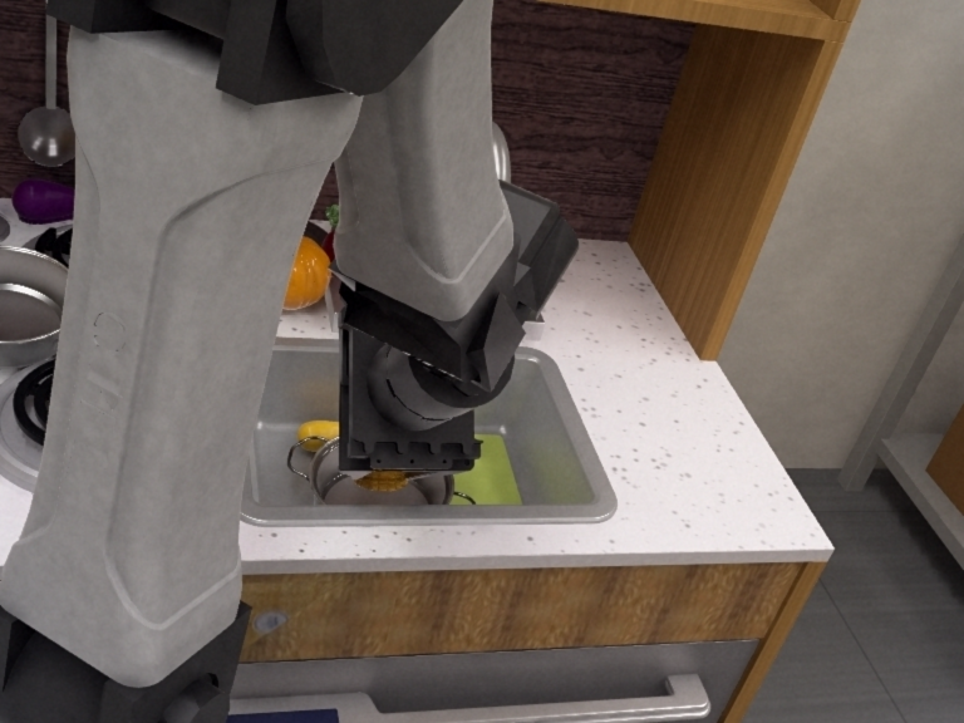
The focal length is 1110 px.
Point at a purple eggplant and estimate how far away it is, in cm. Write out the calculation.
Position in the image: (32, 198)
Endpoints: (43, 179), (43, 224)
Apparent size = 224 − 179 = 45 px
True size ≈ 3.4 cm
Distance = focal length × true size ÷ apparent size = 1110 × 3.4 ÷ 45 = 83.9 cm
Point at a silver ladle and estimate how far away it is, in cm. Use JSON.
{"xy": [35, 129], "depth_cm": 84.9}
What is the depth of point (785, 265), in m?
1.508
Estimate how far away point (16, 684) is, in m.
0.371
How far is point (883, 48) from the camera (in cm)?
133.6
